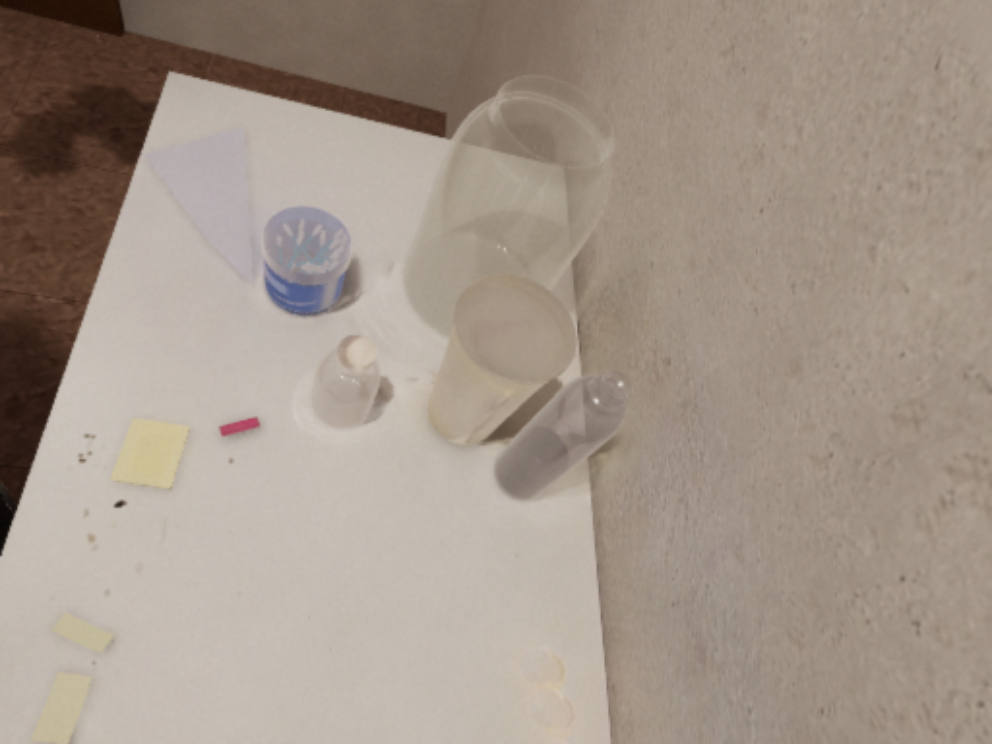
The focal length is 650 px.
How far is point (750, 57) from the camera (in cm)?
45.4
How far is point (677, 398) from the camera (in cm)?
49.7
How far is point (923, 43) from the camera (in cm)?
31.1
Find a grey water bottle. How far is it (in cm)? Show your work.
Pixel: (584, 413)
Edges: (540, 409), (587, 457)
Size in the image = √((587 − 540)² + (457 − 409)²) = 67 px
True size ≈ 5.2 cm
Distance from the camera = focal length × true size / size in the image = 650 × 5.2 / 67 = 50.4 cm
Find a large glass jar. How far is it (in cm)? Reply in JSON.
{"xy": [489, 185], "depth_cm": 50.1}
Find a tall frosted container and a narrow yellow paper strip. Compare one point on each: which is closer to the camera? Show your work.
Tall frosted container: at (537, 341), depth ≈ 51.6 cm
Narrow yellow paper strip: at (80, 634), depth ≈ 45.8 cm
Compare the depths: 45.8 < 51.6
Answer: narrow yellow paper strip
